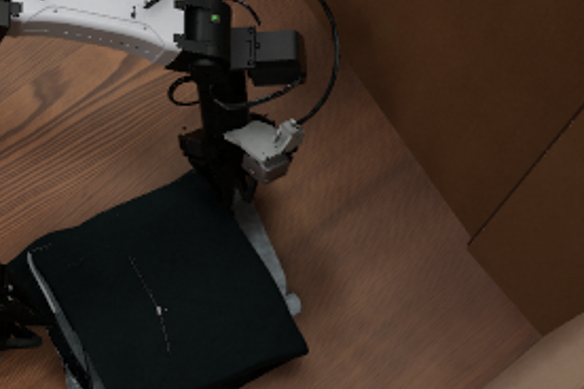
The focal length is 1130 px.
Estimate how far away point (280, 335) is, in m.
1.332
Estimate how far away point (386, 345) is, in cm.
140.4
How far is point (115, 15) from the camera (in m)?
1.153
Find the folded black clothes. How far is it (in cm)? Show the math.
Pixel: (174, 347)
Endpoints: (65, 362), (253, 245)
Size in the image = √((253 − 65)² + (362 − 245)²) = 221 px
Real size ≈ 25.7 cm
Distance = focal length × real size / size in the image = 1130 × 25.7 / 221 = 131.4 cm
